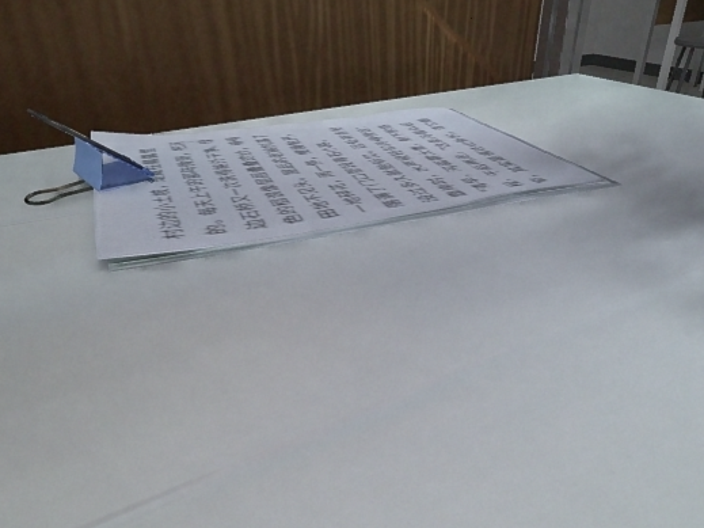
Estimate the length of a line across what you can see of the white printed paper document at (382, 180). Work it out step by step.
Physical size ≈ 30.4 cm
Edge pixels: (93, 202), (581, 166)
Size in the image = √((581 − 93)² + (202 − 166)²) = 489 px
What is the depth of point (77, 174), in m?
0.36
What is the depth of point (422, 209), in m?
0.33
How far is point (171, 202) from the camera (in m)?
0.33
